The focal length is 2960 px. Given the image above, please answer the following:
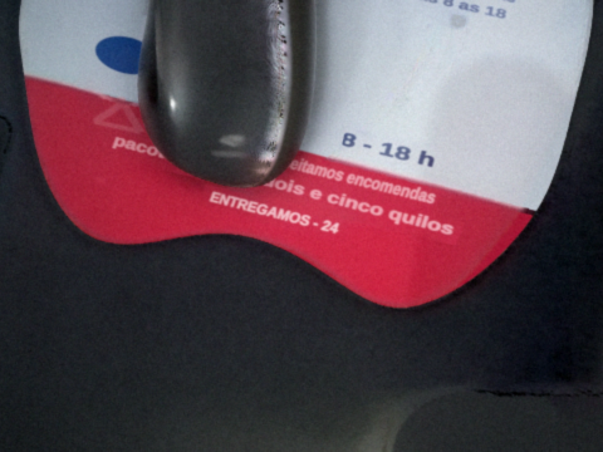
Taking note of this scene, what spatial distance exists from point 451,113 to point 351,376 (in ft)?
0.330

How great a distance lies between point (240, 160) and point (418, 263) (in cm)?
7.3

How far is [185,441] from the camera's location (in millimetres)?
1037

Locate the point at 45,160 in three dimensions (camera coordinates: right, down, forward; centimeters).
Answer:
(-9.1, -2.3, 105.0)

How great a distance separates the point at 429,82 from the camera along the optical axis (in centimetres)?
105.7

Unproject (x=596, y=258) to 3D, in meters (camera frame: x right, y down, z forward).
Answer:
(0.105, 0.011, 1.050)

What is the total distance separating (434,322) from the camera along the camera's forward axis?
41.14 inches

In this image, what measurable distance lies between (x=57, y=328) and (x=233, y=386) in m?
0.065

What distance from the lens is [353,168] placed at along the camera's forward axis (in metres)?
1.051

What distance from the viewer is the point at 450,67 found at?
41.64 inches

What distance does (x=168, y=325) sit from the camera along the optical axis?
1.043 meters

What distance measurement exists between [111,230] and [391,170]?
102 mm

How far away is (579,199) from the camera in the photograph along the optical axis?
1.053 meters

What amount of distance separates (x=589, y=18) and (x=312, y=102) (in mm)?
105

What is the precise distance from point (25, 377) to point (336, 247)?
0.388 feet

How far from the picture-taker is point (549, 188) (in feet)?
3.455

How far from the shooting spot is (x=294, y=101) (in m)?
1.032

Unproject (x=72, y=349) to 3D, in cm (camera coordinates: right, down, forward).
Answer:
(-8.1, 4.3, 104.1)
